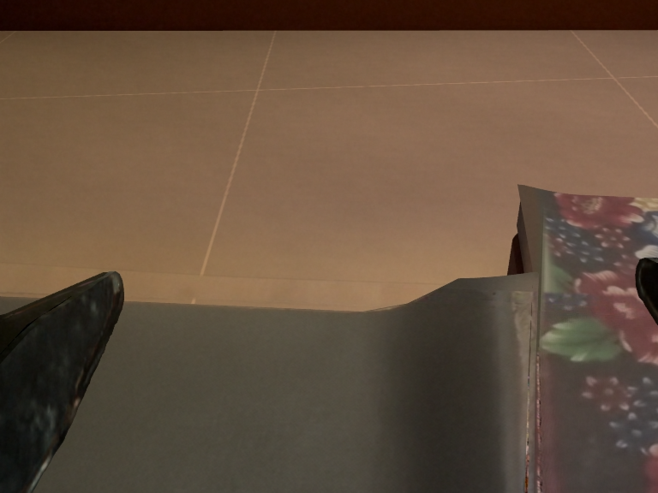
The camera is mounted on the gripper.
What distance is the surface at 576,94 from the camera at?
1.348 m.
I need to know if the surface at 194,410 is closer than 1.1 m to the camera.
Yes.
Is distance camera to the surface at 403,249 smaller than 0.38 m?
No.
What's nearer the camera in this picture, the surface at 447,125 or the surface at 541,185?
The surface at 541,185.
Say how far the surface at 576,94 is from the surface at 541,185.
0.403 m.
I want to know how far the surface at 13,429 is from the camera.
0.084 m.
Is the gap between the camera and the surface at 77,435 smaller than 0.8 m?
Yes.
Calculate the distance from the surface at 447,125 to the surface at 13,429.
1.233 m.
